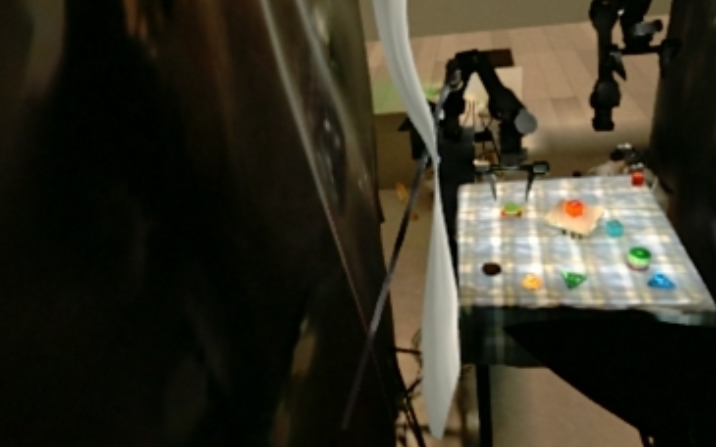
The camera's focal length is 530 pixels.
Who's closer to the camera, the surface at x=644, y=404 or the surface at x=658, y=24? Answer in a sentence.
=> When the surface at x=644, y=404 and the surface at x=658, y=24 are compared by distance to the camera, the closer is the surface at x=644, y=404.
What distance separates the surface at x=644, y=404 from the surface at x=671, y=414? Answer in m. Answer in a sentence.
=> The distance of the surface at x=644, y=404 from the surface at x=671, y=414 is about 0.035 m.
How far do you reckon the surface at x=691, y=287 is from the surface at x=658, y=24? Answer in m. Answer in a sentence.
=> The surface at x=658, y=24 lies at a distance from the surface at x=691, y=287 of about 0.634 m.
Determine whether the surface at x=585, y=189 is located at a distance greater than 3.5 m from the camera. (Y/N)
=> N
Can you tell if the surface at x=697, y=387 is closer to the camera than the surface at x=705, y=297? (Y/N)
=> Y
distance camera the surface at x=671, y=414
Answer in m. Answer in a sentence.
=> Relative to the camera, the surface at x=671, y=414 sits at a depth of 0.583 m.
Please report the distance between the lens and the surface at x=691, y=287. Answer in m. Answer in a sentence.
=> The distance from the camera to the surface at x=691, y=287 comes out to 1.079 m.
Give an estimate of the distance between the surface at x=697, y=387 and the surface at x=705, y=297. Answer in m. Answer in a sentence.
=> The Euclidean distance from the surface at x=697, y=387 to the surface at x=705, y=297 measures 0.488 m.
